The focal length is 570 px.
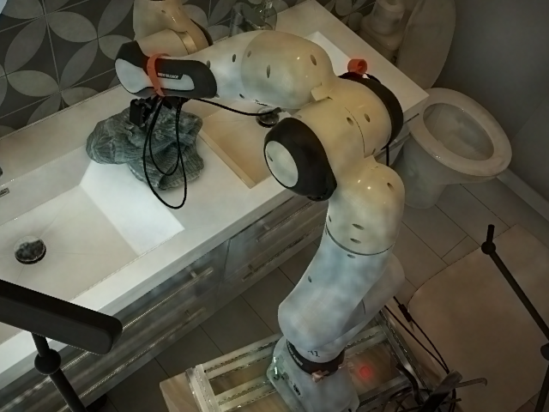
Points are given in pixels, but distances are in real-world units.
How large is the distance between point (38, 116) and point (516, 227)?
82.13 inches

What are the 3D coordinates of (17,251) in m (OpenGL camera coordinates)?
(-0.591, -0.106, -1.309)

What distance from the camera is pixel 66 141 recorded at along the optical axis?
1.368 meters

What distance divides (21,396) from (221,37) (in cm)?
106.8

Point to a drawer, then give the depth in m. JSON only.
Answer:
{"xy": [295, 208], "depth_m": 1.556}

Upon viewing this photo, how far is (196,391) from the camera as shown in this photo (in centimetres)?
121.3

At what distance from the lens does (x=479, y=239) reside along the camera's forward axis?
253.2 centimetres

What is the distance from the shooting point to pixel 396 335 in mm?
1365

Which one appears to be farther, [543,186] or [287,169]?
[543,186]

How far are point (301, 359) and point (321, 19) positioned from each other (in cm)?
109.8

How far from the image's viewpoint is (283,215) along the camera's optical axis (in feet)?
5.028

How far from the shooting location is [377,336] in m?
1.357

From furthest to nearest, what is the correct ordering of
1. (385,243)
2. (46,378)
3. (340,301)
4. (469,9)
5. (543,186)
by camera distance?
(543,186), (469,9), (46,378), (340,301), (385,243)

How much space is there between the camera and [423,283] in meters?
2.357

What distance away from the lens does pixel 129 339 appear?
1404 millimetres

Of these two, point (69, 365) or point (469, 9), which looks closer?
point (69, 365)

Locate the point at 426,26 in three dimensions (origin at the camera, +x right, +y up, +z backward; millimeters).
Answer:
(565, 667, -2137)

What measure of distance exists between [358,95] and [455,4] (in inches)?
76.46
